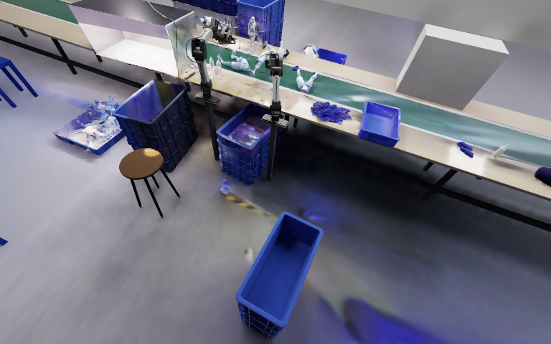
(1) Distance from camera: which is greater, the grey cabinet @ column 450, row 79 or the round stool @ column 140, row 168? Answer in JSON.
Solution: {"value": "grey cabinet"}
(2) Figure out the depth difference between the crates @ column 234, row 171 and the closer spot at column 226, row 41
Report lengths in m. Answer in JSON.
Solution: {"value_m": 0.43}
(3) Hey, which is nearer the camera, the shiny metal sheet structure @ column 120, row 25 or the blue crate @ column 267, row 287? Answer in JSON.
Solution: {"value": "blue crate"}
(4) The crates @ column 234, row 171 and the grey cabinet @ column 450, row 79: distance (m)? Answer in JSON.
Solution: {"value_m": 2.13}
(5) Give the depth of the spot at column 233, row 143 relative to the camera. Report lengths in m. Answer in JSON.
Solution: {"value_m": 2.03}
(6) how far is the shiny metal sheet structure @ column 120, row 25 from the round stool @ column 140, row 168 in real life
Report lengths in m. Answer in JSON.
Solution: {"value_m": 1.27}
(7) the spot at column 154, row 150 vs the spot at column 263, row 69, which is further away
Answer in JSON.
Solution: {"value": "spot at column 263, row 69"}
(8) how far past the spot at column 448, row 48 is the spot at column 197, row 22, depth-wise
Report lengths in m. Answer in JSON.
Solution: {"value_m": 1.37}
